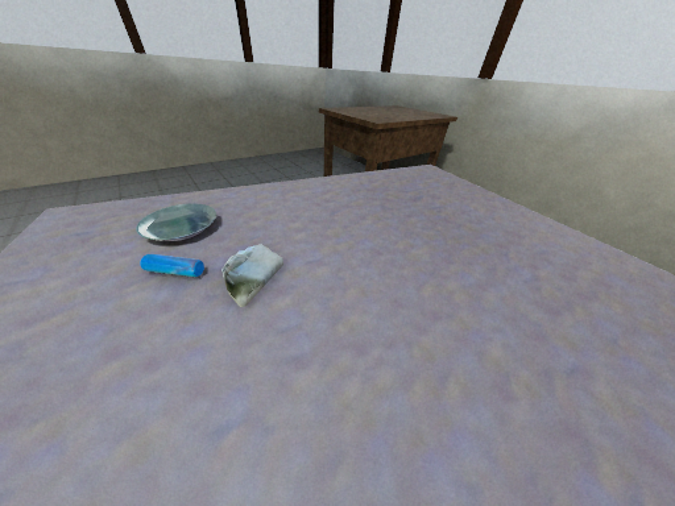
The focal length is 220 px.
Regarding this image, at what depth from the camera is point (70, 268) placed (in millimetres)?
223

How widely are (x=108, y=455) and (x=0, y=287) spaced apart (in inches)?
8.48

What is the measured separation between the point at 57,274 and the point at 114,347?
0.129 metres

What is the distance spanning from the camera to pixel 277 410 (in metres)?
0.141

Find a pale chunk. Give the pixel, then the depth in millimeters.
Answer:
(241, 269), 218 millimeters

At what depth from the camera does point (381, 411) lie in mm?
143

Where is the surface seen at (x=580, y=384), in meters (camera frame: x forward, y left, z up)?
(0.164, -0.184, -0.099)

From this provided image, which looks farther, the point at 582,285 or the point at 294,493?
the point at 582,285

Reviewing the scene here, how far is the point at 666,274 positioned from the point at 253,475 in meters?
0.489

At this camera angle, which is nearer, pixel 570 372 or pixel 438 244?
pixel 570 372

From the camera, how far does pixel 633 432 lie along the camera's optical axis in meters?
0.142

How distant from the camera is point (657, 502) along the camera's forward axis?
4.67 inches

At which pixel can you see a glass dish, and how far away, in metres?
(173, 218), 0.299 metres

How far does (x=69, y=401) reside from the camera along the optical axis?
13.8 cm

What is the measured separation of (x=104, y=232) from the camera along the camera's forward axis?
270mm

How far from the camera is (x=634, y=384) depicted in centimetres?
16.6

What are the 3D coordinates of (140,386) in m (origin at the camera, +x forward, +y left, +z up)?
(0.146, 0.133, -0.090)

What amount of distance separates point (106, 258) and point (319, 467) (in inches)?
11.43

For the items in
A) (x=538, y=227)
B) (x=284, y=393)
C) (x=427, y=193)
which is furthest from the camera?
(x=427, y=193)
